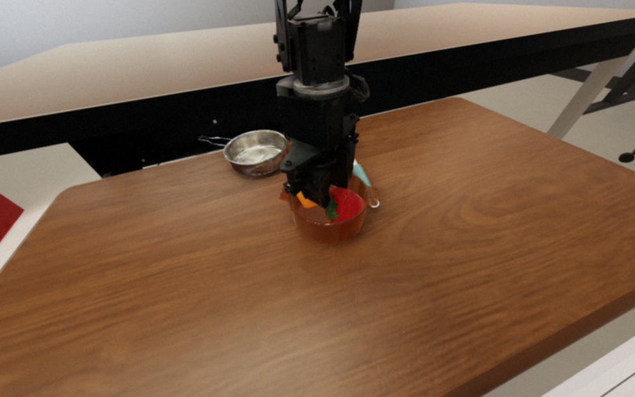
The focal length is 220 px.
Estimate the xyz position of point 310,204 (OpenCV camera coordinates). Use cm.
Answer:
(-0.8, 0.7, 23.3)

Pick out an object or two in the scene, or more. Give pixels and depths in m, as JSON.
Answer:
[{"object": "silver metal pan", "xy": [257, 158], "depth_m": 0.353}]

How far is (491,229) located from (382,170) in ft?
0.462

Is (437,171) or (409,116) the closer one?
(437,171)

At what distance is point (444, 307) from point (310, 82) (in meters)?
0.202

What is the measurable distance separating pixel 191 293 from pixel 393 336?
7.09 inches

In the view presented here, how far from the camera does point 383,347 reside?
0.539ft

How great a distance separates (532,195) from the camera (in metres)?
0.265

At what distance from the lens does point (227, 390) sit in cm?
15.0

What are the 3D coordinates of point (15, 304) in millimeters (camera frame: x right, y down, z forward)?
(-289, 101, 201)

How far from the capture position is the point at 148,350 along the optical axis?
169 millimetres

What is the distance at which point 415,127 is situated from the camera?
39.6cm

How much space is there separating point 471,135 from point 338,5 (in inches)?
13.25

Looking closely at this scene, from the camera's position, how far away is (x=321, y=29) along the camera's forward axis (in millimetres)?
123

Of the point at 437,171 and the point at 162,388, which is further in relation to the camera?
the point at 437,171

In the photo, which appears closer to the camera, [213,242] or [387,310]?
[387,310]

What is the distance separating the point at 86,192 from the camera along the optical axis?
1.034 feet

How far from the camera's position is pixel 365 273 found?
0.206 meters
